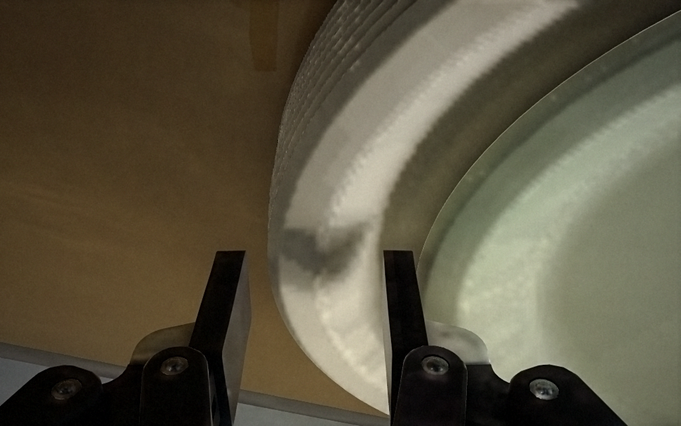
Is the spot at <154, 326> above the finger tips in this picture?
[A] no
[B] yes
A
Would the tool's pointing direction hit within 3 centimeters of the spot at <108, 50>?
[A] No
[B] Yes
A
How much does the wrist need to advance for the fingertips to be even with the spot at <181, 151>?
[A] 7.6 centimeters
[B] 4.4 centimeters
B
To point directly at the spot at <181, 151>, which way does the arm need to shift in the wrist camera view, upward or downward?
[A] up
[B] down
A
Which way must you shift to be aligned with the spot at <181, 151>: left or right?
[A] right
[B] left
B
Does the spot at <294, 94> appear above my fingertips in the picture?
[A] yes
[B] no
A
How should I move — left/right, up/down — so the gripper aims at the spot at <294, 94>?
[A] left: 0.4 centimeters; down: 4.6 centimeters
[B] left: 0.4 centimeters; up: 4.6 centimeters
B
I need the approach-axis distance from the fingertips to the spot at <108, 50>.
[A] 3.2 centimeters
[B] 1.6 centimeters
A
